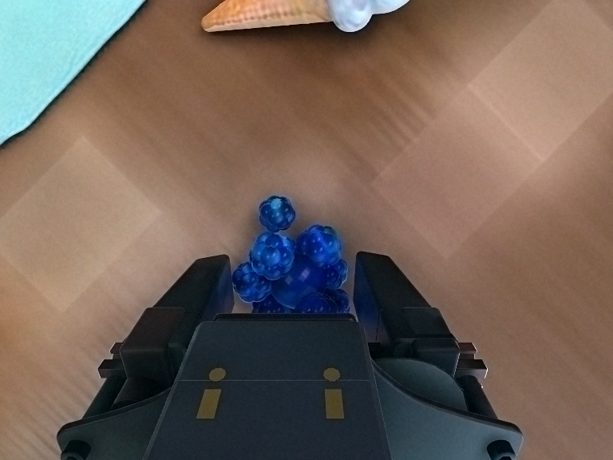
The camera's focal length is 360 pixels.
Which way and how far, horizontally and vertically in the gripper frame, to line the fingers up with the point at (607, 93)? To center the point at (607, 93) on the tool axis, the gripper moves 5.7in right and 2.4in up.
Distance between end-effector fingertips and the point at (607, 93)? About 6.7in straight-line.
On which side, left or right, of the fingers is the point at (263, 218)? Left, that's it.
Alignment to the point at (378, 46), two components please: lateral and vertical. 1.5in right and 3.2in up to line up with the point at (378, 46).
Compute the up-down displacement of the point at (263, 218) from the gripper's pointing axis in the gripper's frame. Roughly 0.7in up.
